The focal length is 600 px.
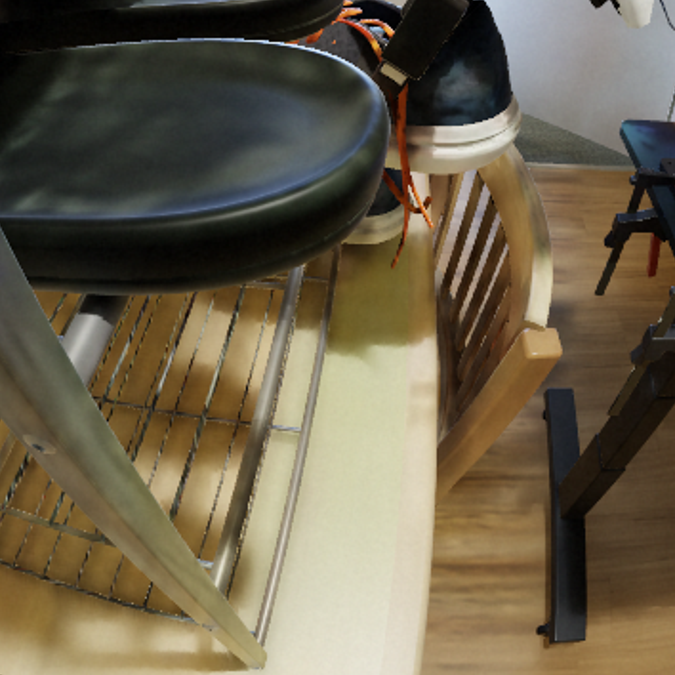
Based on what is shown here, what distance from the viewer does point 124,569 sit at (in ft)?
1.589

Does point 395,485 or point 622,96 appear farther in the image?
point 622,96

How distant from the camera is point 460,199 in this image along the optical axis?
1.941 meters

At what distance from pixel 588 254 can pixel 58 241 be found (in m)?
1.875

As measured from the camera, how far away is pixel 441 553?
1.239 meters

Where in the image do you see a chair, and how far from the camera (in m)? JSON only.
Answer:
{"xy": [519, 346], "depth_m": 0.522}

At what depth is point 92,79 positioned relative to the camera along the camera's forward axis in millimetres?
154

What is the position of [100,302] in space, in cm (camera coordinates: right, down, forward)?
(-5.2, -0.7, 12.5)

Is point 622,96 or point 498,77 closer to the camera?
point 498,77

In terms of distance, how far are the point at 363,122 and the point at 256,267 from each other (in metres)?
0.040

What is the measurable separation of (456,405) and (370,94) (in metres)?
0.710

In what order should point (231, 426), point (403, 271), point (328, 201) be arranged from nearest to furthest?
point (328, 201) → point (231, 426) → point (403, 271)

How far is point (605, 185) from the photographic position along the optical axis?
196.8 centimetres

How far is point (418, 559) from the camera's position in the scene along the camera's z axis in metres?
0.498

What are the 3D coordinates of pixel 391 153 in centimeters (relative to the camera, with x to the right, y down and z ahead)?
(4.0, -12.7, 40.3)

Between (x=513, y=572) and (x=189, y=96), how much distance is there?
4.201 ft

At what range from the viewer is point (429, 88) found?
1.190 feet

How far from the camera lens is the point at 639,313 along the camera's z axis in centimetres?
161.4
